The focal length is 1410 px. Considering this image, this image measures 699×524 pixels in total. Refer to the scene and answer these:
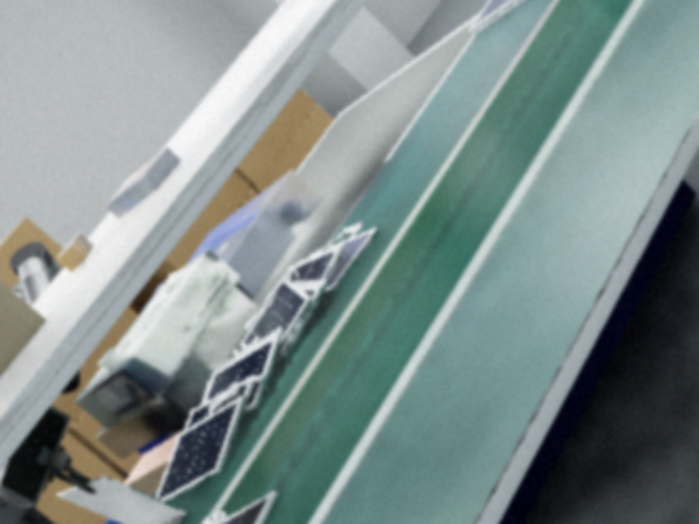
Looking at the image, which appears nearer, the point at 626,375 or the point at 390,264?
the point at 390,264

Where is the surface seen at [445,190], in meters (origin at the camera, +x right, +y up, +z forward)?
(0.173, 0.129, 2.548)

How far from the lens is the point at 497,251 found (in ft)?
6.795

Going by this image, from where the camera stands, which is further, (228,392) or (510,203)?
(228,392)

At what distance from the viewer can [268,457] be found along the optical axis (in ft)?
7.273

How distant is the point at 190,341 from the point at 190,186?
3.931ft

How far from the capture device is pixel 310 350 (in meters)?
2.478

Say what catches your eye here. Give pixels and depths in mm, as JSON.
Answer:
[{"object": "white machine box", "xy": [180, 329], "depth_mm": 2900}, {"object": "green conveyor belt", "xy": [554, 78], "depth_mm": 2515}]

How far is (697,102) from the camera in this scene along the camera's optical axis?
1875 millimetres

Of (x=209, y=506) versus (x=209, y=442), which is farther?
(x=209, y=442)

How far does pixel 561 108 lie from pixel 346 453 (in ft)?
2.454

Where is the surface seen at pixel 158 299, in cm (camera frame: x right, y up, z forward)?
(-41.5, -8.3, 305.5)

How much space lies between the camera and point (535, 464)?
3093mm

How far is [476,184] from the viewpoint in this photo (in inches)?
95.17

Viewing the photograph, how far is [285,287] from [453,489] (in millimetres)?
1197

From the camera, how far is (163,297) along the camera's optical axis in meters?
3.031

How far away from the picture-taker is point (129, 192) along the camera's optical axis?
6.531ft

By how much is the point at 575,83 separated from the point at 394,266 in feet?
1.436
